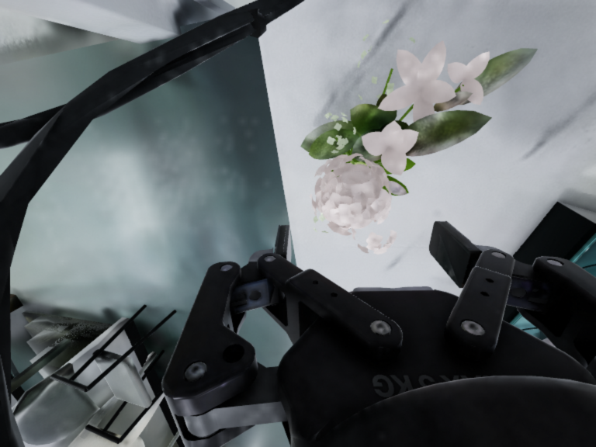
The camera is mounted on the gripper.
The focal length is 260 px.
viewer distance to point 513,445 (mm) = 31
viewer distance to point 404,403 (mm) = 40
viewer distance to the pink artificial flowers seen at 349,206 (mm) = 204
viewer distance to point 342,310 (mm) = 79
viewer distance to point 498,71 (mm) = 221
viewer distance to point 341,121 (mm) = 278
